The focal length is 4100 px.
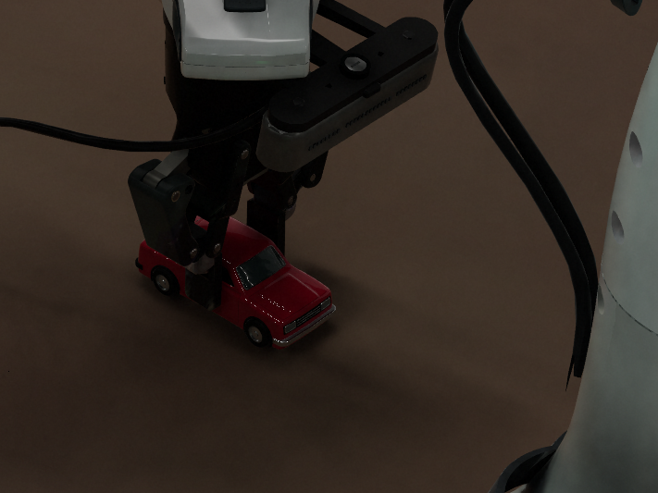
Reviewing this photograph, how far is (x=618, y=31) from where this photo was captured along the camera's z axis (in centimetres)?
240.2

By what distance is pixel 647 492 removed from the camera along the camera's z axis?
4.494 feet

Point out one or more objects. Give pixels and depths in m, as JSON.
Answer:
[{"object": "red toy car", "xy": [258, 302], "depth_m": 2.169}]

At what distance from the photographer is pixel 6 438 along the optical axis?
212.5cm

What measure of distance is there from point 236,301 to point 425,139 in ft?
0.661

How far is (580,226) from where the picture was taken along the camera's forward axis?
141.2 centimetres

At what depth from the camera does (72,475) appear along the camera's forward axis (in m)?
2.103

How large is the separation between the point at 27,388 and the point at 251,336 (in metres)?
0.122

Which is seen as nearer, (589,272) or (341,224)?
(589,272)

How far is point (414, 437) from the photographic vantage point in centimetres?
212.6

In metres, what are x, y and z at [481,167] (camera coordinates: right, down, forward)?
(0.086, -0.044, 2.302)

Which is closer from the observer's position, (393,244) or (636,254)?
(636,254)

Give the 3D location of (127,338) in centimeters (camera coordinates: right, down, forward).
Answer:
(-10.8, 4.9, 218.8)

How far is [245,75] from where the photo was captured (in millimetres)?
2020

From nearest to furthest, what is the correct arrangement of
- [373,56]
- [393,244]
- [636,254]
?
[636,254], [373,56], [393,244]

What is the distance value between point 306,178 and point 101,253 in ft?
0.425

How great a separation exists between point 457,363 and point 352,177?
0.169m

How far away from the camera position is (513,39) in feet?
7.863
